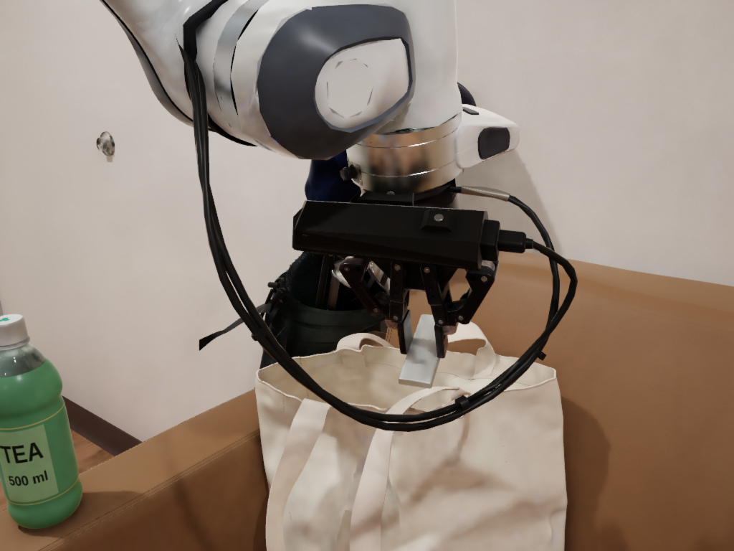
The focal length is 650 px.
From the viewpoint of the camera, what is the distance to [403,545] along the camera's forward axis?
2.325ft

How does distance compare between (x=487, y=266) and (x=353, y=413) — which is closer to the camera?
(x=353, y=413)

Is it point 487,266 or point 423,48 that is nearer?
point 423,48

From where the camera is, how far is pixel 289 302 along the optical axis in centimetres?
98.7

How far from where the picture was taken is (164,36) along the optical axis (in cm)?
41.4

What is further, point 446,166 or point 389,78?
point 446,166

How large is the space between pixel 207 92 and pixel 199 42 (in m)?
0.030

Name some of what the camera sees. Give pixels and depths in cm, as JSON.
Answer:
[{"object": "small grey white bar", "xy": [416, 365], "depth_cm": 58.1}]

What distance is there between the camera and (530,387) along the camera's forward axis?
0.673m

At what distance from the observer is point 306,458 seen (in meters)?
0.689

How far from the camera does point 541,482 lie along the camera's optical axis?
68.5 cm

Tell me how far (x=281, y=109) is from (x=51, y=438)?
16.54 inches

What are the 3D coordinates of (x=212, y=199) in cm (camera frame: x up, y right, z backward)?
(4.4, -8.8, -37.0)

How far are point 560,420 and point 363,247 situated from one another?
38.1 cm

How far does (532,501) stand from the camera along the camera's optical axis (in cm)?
68.4

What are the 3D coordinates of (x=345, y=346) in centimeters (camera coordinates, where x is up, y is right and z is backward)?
(-8.7, -2.7, -79.4)

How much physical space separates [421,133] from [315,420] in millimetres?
349

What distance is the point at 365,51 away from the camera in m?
0.364
